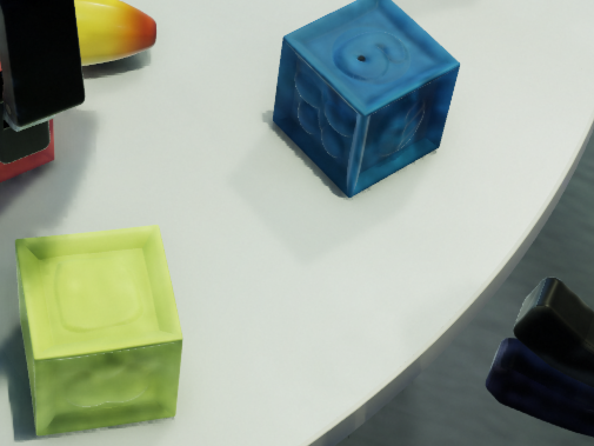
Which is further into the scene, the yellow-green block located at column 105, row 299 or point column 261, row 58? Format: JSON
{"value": "point column 261, row 58"}
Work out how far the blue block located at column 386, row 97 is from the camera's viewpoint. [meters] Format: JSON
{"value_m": 0.685}
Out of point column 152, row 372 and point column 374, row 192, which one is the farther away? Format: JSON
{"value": "point column 374, row 192"}
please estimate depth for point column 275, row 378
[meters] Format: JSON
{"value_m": 0.657}
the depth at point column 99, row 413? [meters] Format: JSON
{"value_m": 0.632}
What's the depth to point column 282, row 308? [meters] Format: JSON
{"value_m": 0.679}
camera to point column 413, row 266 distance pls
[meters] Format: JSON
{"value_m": 0.700}
